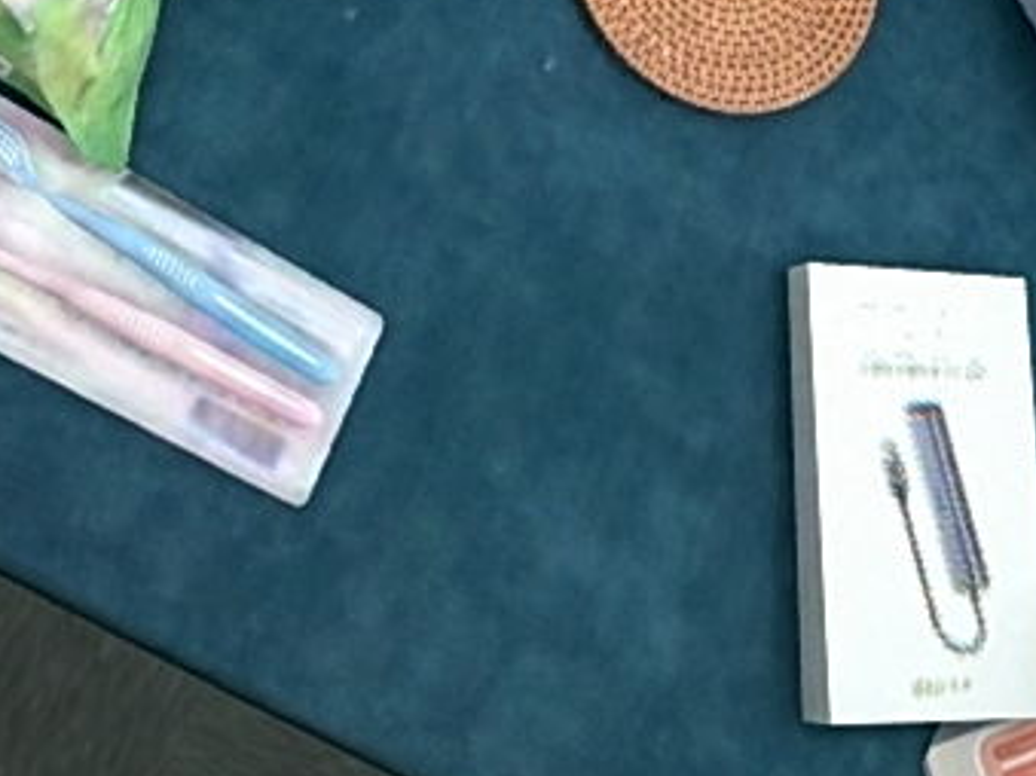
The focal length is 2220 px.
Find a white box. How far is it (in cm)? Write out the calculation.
Position in the image: (945, 496)
Edges: (914, 272), (928, 720)
Apparent span = √((928 - 914)² + (720 - 272)²) = 448 px
True span ≈ 19.1 cm
Distance = focal length × true span / apparent span = 2220 × 19.1 / 448 = 94.6 cm
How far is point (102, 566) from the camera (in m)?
0.857
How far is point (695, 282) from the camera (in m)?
0.957
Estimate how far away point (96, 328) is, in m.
0.869
